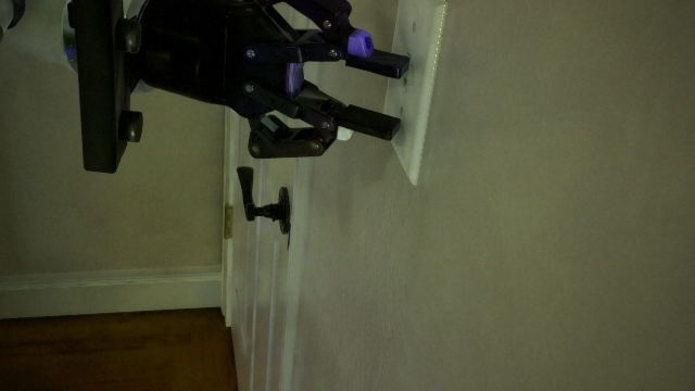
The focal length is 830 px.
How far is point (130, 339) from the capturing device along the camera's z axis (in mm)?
2161

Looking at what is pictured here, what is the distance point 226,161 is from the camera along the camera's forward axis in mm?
1999

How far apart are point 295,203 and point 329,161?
14.1cm

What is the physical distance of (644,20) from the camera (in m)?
0.288

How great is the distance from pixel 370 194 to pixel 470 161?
22.3 centimetres

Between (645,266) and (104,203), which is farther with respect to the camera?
(104,203)

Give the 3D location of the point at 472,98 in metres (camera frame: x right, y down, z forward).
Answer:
(0.067, -0.052, 0.447)

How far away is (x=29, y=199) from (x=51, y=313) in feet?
1.190

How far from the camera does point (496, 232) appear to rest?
1.381 feet

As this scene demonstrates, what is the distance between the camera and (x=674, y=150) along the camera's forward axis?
0.274 m

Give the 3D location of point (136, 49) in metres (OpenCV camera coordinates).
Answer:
(-0.127, -0.088, 0.501)

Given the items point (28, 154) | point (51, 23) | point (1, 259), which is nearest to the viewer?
point (51, 23)

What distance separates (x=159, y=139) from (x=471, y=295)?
1.607 metres

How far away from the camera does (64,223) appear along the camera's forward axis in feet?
6.720

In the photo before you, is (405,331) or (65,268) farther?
(65,268)

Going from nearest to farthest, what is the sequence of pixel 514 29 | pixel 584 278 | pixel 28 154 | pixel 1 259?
1. pixel 584 278
2. pixel 514 29
3. pixel 28 154
4. pixel 1 259

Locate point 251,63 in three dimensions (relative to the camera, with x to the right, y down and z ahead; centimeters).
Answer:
(-6.4, -8.8, 55.7)

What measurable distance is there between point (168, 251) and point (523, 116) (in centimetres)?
186.4

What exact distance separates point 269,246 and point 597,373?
3.341 feet

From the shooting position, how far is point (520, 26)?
1.268 feet

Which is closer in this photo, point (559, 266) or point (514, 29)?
point (559, 266)

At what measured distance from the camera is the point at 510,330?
1.336 ft

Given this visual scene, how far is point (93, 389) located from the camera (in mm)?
2011
